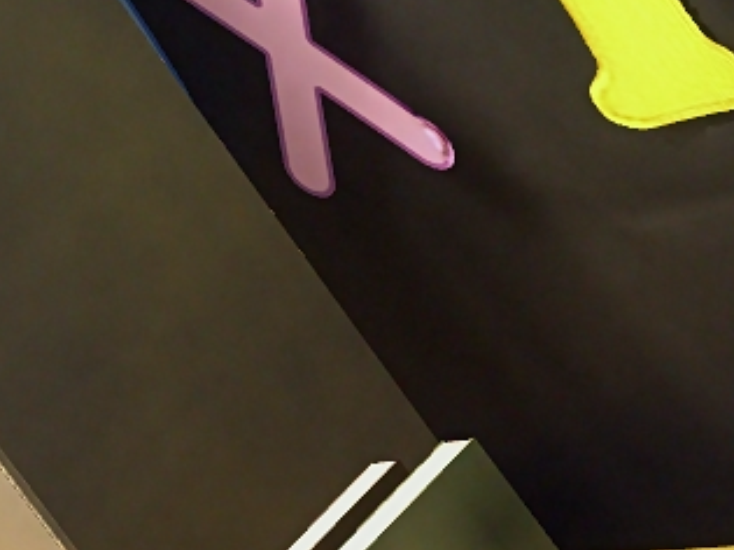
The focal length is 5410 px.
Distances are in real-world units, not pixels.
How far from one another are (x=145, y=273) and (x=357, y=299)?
0.486m

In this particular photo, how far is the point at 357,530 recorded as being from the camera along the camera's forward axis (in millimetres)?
4001

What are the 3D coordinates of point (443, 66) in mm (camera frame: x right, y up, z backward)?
(63, 170, -4408)

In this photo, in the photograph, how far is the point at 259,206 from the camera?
4.288 meters

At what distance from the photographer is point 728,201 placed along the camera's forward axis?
4324 mm

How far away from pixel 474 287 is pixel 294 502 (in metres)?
0.384

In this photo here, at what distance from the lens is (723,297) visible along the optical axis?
4433mm

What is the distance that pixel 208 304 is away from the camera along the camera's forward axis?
4.255 meters

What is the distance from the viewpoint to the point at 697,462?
4.605 meters

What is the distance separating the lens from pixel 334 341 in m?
4.315

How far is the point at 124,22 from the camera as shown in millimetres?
4234

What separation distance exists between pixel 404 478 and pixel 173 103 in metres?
0.377

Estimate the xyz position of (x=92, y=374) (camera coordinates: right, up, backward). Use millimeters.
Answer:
(-213, -77, -4194)

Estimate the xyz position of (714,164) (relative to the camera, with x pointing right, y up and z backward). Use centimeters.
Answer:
(27.6, 8.8, -429.1)

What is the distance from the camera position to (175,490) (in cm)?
422.6

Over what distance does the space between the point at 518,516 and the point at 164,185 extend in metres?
0.425

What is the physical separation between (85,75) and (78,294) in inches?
6.74

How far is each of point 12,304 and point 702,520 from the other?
2.523 feet
